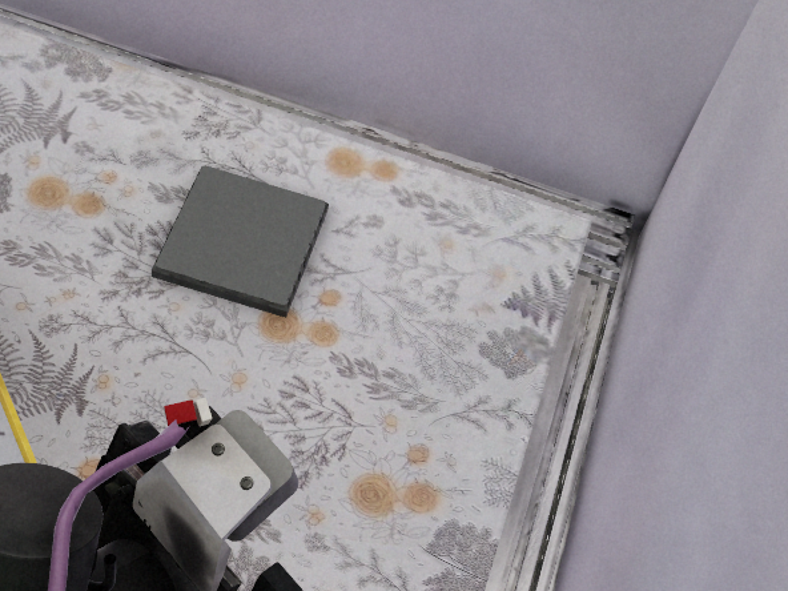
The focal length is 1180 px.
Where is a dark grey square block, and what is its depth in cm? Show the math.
Pixel: (258, 269)
Endpoints: (175, 219), (308, 260)
Span in the image = √((308 − 175)² + (260 − 219)²) = 139 px
Actual span ≈ 13.1 cm
Depth = focal length × actual span / span in the image = 1180 × 13.1 / 139 = 111.2 cm
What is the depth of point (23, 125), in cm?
117.6
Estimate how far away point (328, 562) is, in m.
0.958
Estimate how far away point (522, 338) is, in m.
1.100
